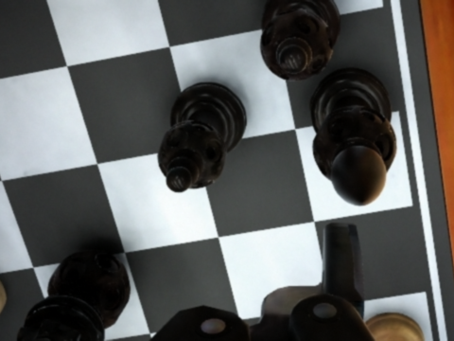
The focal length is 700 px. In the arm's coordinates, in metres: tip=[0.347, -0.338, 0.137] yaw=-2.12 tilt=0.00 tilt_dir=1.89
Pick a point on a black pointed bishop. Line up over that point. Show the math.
Black pointed bishop: at (339, 124)
Spot straight below the gripper: (390, 128)
Gap right in the picture ~ -0.022 m
Gap up in the picture ~ 0.016 m
Picture right, in the arm's axes = (cos(yaw), sin(yaw)) = (cos(-2.12), sin(-2.12)) = (-0.522, -0.853)
Picture up, in the arm's axes = (-sin(yaw), cos(yaw)) = (0.853, -0.522)
Move = gap right * picture right + gap up * picture up = -0.022 * (-0.522, -0.853) + 0.016 * (0.853, -0.522) = (0.025, 0.010) m
Goal = tip + move = (0.347, -0.338) + (0.025, 0.010) = (0.372, -0.328) m
Length of the move = sqrt(0.025**2 + 0.010**2) = 0.027 m
Lined up before moving (within 0.02 m)? 0.027 >= 0.02, so no
